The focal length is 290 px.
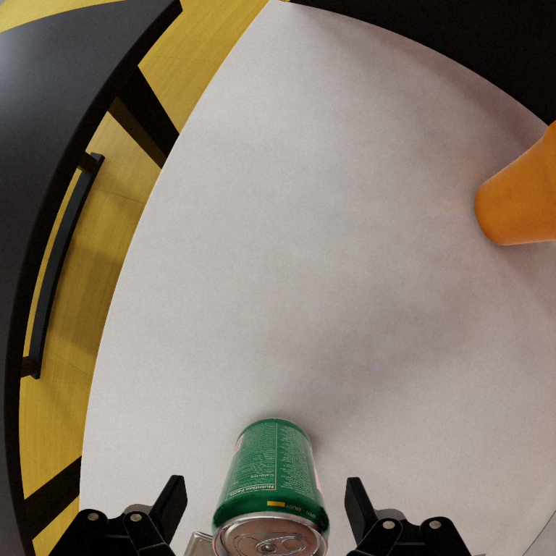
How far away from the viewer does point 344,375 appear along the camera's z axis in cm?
19.0

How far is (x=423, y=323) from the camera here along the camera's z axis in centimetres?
19.2

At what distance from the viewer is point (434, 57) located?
0.677 ft

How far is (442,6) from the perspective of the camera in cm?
15.1

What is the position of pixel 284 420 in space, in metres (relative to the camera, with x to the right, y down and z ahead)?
(0.005, 0.097, 0.181)

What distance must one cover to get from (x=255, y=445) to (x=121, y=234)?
3.319ft

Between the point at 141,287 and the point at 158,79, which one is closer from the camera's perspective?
the point at 141,287

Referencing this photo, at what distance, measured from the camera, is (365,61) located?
0.205 meters

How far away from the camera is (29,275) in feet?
0.688

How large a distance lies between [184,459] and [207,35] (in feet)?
5.073

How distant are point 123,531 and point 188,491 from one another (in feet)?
0.441

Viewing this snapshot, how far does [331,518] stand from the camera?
183 millimetres

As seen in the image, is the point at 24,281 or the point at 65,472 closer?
the point at 24,281

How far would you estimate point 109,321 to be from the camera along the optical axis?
0.193 meters

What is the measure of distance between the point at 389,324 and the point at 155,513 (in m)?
0.181

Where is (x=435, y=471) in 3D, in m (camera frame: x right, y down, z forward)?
(0.136, 0.167, 0.184)

